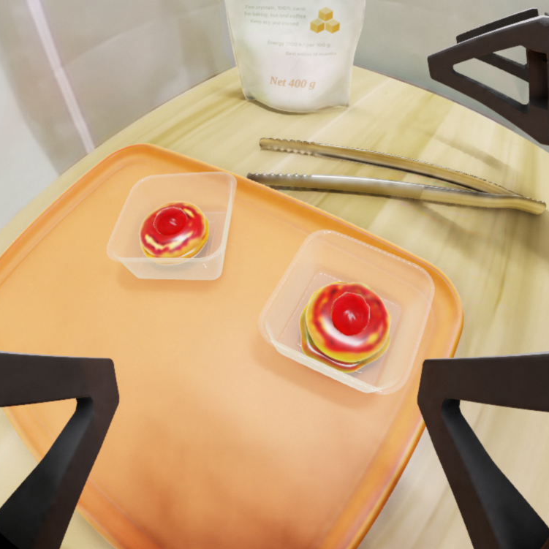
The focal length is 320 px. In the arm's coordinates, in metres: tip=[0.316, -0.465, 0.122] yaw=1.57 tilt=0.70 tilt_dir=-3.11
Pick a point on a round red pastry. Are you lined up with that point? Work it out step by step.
Round red pastry: at (357, 313)
Going straight down, the gripper lands at: (273, 419)
Error right in the image ≈ 0.039 m
Error up in the image ≈ 0.042 m
Image right, in the arm's axes = (cos(yaw), sin(yaw)) = (cos(1.57), sin(1.57)) = (0.001, 1.000)
Image up, in the arm's axes = (-sin(yaw), cos(yaw)) = (-1.000, 0.001)
Move = error right × image right + error up × image up = 0.039 × (0.001, 1.000) + 0.042 × (-1.000, 0.001) = (-0.042, 0.039) m
New position = tip + move = (0.316, -0.465) + (-0.042, 0.039) = (0.274, -0.426) m
Distance to move = √((-0.042)² + 0.039²) = 0.057 m
Lined up (within 0.02 m)? 0.057 ≥ 0.02, so no
